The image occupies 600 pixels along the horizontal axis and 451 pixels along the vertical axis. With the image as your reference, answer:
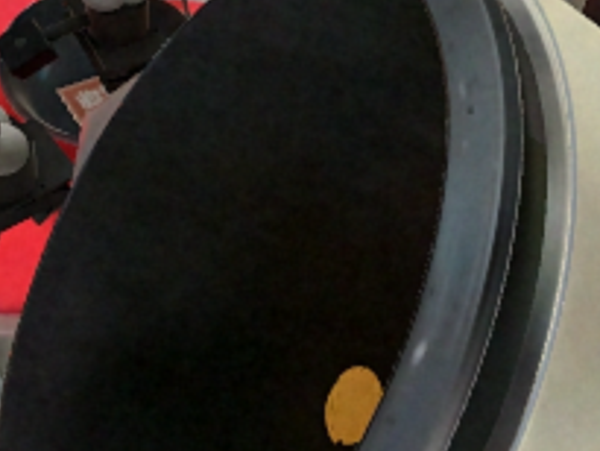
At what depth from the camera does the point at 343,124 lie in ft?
2.464

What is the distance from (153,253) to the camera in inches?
29.58

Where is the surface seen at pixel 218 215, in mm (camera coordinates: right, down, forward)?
(-52, -7, 765)

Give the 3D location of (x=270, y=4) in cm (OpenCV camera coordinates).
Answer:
(-1.6, -13.0, 66.5)

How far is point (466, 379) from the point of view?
0.385m

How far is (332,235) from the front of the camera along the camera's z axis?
2.637ft

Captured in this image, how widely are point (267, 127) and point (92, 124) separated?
5.18 inches

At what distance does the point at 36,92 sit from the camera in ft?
3.992

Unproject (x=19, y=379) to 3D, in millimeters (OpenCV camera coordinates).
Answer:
(-156, 88, 687)

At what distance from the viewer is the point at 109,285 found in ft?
2.422

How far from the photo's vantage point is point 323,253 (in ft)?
2.646

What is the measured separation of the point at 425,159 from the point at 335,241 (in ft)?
0.293

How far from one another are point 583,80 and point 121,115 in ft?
1.087

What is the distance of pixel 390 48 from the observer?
0.690 metres

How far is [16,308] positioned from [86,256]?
39.0 cm

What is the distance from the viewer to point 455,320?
392 mm
